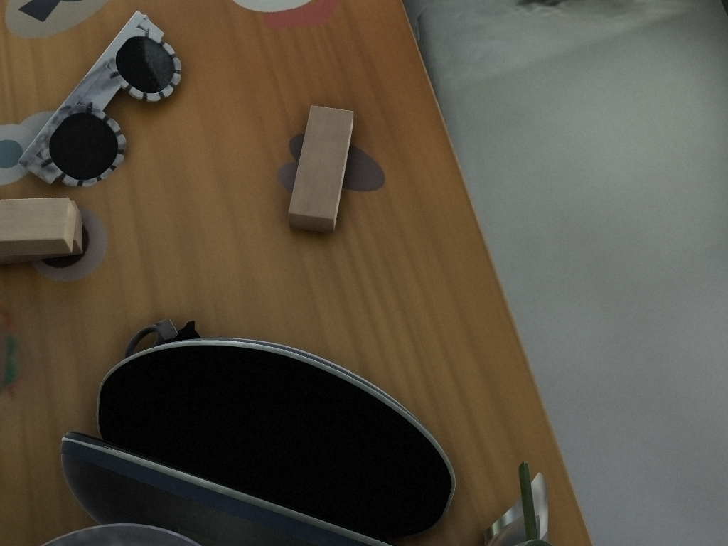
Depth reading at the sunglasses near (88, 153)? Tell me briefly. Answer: About 450 millimetres.
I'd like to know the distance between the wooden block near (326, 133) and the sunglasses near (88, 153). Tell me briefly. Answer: I'd say 134 millimetres.
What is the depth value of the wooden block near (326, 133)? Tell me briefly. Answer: It's roughly 457 millimetres from the lens.
